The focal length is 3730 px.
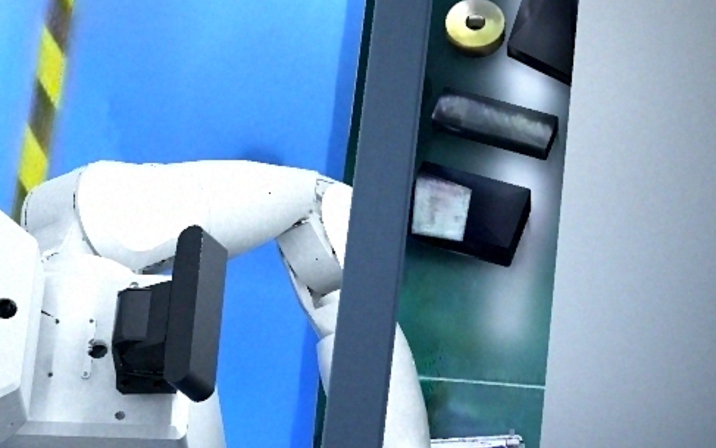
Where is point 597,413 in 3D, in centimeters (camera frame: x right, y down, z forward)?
(24.1, 19.1, 375.0)

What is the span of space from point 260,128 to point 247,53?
138 millimetres

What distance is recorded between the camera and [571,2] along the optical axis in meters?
4.742

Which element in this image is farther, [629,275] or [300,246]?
[300,246]

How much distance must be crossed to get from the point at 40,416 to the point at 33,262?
0.496 ft

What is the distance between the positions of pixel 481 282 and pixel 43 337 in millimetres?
986

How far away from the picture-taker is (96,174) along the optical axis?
3.855 m

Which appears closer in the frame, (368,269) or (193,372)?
(368,269)

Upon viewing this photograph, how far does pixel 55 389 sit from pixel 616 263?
60.6 cm

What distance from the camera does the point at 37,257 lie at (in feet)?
12.039

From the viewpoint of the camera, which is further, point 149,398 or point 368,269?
point 149,398

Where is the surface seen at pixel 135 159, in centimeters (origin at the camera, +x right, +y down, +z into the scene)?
(-33.0, -9.6, 554.8)

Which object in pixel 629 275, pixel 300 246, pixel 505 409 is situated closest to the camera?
pixel 629 275

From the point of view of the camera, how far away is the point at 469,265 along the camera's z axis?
15.001ft

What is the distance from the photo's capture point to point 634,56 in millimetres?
3976

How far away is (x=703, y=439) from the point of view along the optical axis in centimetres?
372.9

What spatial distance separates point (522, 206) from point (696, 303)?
0.769 metres

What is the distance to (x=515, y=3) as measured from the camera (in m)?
4.775

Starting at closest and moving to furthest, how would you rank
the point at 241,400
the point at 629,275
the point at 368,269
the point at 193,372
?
the point at 368,269 → the point at 193,372 → the point at 629,275 → the point at 241,400

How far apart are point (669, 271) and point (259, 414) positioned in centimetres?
156.3

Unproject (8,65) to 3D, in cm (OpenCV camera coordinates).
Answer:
(-53.0, -24.0, 564.8)

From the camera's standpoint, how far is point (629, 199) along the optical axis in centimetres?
388.2

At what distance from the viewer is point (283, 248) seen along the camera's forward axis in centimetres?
420.3
